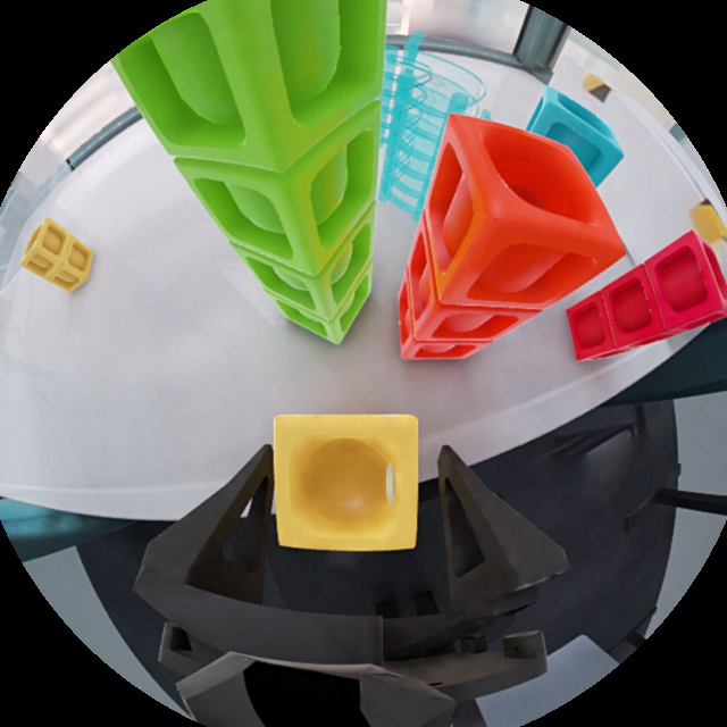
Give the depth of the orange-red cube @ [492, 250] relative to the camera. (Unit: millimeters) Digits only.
52
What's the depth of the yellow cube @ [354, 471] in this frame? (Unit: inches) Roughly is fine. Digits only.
3
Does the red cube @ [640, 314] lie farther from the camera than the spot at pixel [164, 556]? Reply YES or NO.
YES
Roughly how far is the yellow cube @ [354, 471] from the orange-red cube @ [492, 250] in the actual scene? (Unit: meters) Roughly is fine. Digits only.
0.08
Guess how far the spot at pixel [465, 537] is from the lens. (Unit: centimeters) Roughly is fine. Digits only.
10
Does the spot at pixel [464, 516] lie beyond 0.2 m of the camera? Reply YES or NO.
NO
